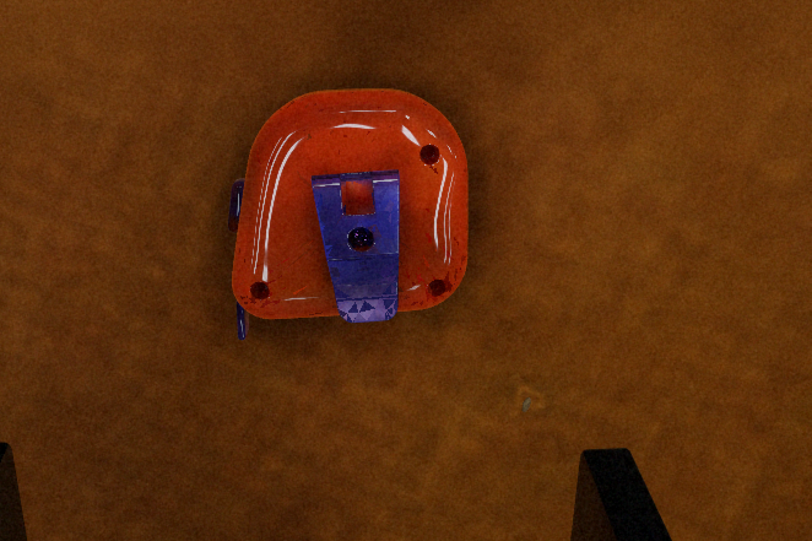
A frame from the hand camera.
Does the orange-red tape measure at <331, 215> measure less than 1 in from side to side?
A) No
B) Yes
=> A
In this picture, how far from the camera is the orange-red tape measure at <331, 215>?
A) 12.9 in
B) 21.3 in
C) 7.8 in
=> C
